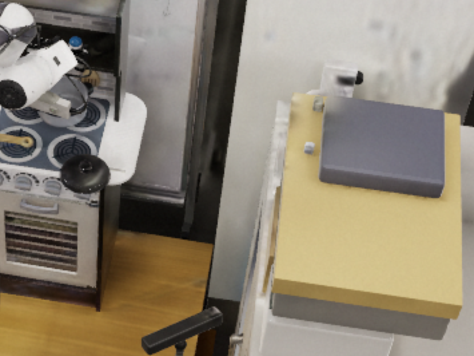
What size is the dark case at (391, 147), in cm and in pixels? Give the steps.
Actual span ≈ 23.1 cm
Endpoints: (320, 138), (444, 155)
Apparent span = √((444 - 320)² + (155 - 138)²) = 125 px
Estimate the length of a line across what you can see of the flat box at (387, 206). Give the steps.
Actual span ≈ 33.4 cm
Endpoints: (280, 196), (461, 214)
Apparent span = √((461 - 280)² + (214 - 196)²) = 182 px
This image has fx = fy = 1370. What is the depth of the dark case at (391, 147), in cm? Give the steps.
Depth = focal length × actual span / apparent span = 1370 × 23.1 / 125 = 253.2 cm
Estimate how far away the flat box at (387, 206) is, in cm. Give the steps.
Depth = focal length × actual span / apparent span = 1370 × 33.4 / 182 = 251.4 cm
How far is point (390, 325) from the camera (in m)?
2.514
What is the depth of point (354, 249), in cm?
246.2
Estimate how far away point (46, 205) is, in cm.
332.4
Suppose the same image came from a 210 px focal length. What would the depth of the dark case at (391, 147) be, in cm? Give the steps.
Depth = focal length × actual span / apparent span = 210 × 23.1 / 125 = 38.8 cm
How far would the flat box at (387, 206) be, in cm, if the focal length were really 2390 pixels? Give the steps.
Depth = focal length × actual span / apparent span = 2390 × 33.4 / 182 = 438.6 cm
